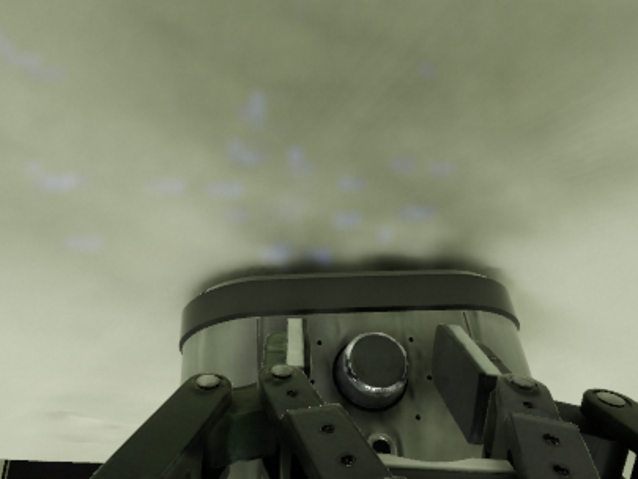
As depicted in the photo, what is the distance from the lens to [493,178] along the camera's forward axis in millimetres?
159

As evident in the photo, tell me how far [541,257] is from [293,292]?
0.105 m

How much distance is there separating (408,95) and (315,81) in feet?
0.082

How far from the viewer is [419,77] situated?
12.3 centimetres

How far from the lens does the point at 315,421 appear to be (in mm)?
92

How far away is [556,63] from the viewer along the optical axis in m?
0.124

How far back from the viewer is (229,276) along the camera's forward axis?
197 mm

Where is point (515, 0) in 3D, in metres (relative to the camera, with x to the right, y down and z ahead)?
(0.041, -0.051, 0.109)

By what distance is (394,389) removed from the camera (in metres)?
0.153

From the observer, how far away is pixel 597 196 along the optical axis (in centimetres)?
17.3

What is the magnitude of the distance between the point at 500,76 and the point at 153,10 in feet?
0.278

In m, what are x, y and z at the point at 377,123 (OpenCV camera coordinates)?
(0.015, -0.032, 0.134)

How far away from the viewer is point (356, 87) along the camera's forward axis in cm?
12.3

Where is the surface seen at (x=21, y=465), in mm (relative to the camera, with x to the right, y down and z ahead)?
(-522, 395, 755)

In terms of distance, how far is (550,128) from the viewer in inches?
5.62
